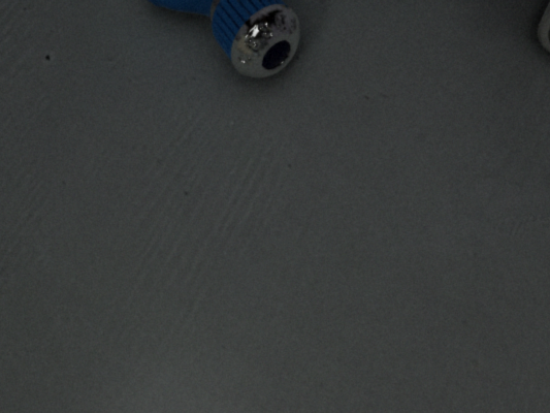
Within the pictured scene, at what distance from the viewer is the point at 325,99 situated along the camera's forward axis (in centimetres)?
20.6

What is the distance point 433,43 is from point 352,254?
13.5 cm

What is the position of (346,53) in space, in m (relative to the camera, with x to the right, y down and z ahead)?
(0.041, -0.088, 0.214)

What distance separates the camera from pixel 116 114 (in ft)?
0.636

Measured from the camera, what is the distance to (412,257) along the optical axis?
0.630 ft

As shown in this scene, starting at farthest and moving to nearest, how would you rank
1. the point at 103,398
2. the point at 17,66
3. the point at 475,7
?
the point at 475,7 → the point at 17,66 → the point at 103,398

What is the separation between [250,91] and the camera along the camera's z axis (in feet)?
0.667

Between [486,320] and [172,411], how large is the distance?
15.8 cm

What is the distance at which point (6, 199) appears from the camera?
180 mm

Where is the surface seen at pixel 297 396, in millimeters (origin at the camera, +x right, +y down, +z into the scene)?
(10, 88, 173)

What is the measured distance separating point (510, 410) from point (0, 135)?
0.934ft

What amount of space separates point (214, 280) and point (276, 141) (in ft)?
0.258

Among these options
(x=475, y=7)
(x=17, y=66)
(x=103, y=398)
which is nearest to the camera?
(x=103, y=398)

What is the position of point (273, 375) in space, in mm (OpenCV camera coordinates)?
(-1, 79, 174)

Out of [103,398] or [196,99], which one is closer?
[103,398]

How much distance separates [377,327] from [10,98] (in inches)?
8.63

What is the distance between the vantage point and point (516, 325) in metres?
0.190

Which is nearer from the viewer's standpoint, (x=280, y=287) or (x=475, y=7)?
(x=280, y=287)

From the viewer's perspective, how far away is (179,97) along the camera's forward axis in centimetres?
19.9

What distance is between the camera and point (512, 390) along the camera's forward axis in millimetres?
183

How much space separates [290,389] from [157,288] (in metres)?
0.078

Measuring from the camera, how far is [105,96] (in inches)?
7.69
